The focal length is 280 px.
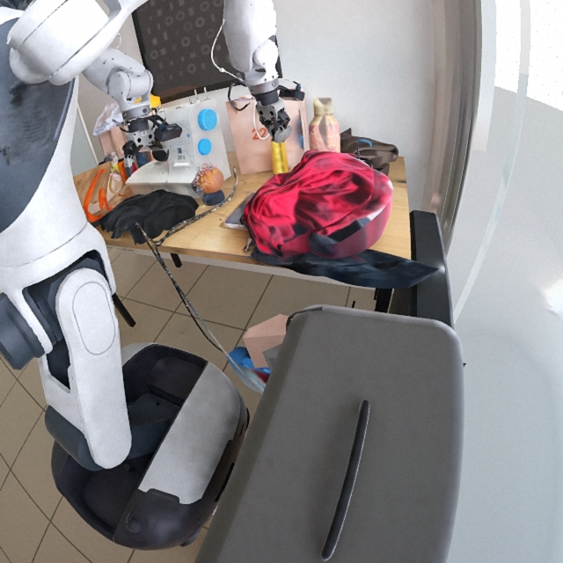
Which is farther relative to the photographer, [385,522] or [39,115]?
[39,115]

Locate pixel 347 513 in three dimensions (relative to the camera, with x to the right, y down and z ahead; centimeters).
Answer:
(6.4, 22.4, 20.4)

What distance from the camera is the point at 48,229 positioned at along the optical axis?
14.39 inches

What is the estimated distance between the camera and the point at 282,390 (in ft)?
1.038

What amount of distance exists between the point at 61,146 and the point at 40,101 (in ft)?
0.324

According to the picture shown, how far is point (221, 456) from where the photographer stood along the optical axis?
68.9 centimetres

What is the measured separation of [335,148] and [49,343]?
0.776m

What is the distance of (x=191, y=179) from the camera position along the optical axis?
0.773 m

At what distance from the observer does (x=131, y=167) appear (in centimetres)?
61.6

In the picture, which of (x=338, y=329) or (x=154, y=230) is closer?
(x=338, y=329)

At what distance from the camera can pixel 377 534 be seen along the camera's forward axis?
0.597 ft

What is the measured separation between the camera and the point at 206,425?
2.343 ft

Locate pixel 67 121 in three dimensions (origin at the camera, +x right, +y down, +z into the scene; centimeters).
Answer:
(-36.7, -27.4, 33.3)

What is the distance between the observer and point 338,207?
491mm

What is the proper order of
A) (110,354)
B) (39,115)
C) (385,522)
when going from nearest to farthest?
(385,522) → (39,115) → (110,354)

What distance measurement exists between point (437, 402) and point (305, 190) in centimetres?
41.5

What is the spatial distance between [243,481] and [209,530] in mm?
70
